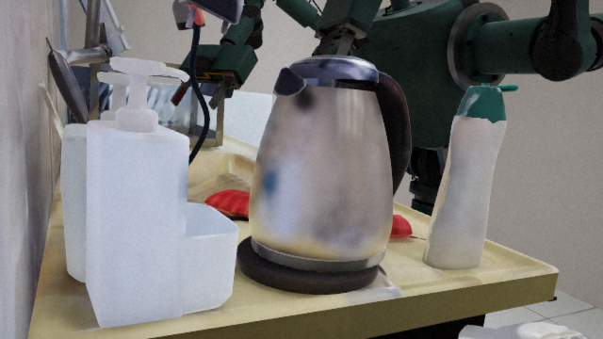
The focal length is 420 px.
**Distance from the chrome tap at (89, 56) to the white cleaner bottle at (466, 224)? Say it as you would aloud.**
six hundred fifteen millimetres

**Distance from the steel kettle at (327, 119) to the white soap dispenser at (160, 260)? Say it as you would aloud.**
one hundred eighty-nine millimetres

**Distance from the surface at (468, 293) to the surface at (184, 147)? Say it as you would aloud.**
three hundred twelve millimetres

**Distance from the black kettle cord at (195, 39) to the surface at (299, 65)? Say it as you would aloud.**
ninety-eight millimetres

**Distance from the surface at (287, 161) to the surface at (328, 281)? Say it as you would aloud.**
one hundred fifteen millimetres

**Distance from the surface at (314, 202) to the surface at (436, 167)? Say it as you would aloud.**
seven hundred ten millimetres

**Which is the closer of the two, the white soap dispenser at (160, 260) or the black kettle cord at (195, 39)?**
the white soap dispenser

